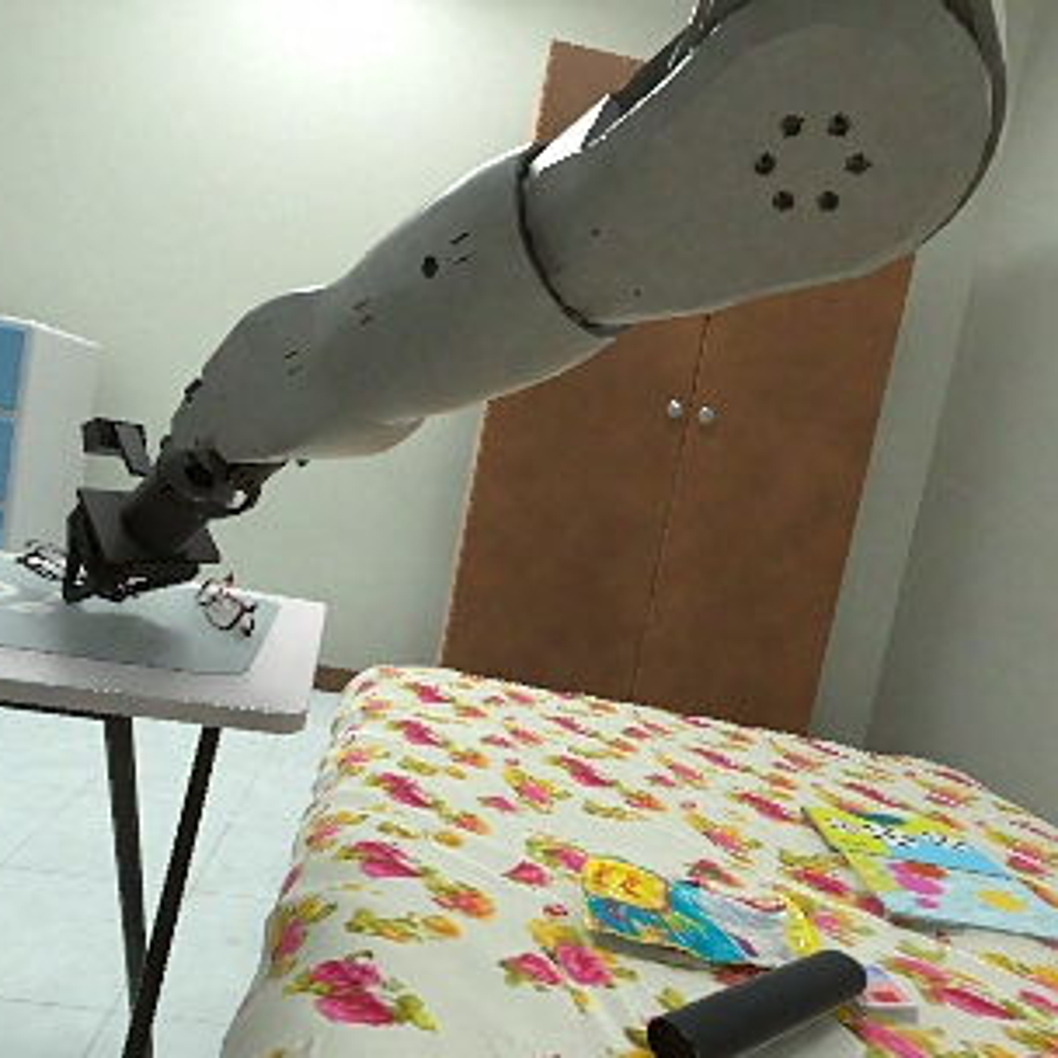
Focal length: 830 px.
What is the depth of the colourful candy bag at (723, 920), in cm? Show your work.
Actual size ≈ 21.3 cm
Opposite edges: (581, 891), (817, 940)
Size in the image = sqrt((817 - 581)^2 + (940 - 891)^2) = 241 px
Depth = focal length * actual size / size in the image = 830 * 21.3 / 241 = 73.4 cm
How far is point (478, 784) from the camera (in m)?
1.042
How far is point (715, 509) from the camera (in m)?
2.108
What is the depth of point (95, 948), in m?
1.177
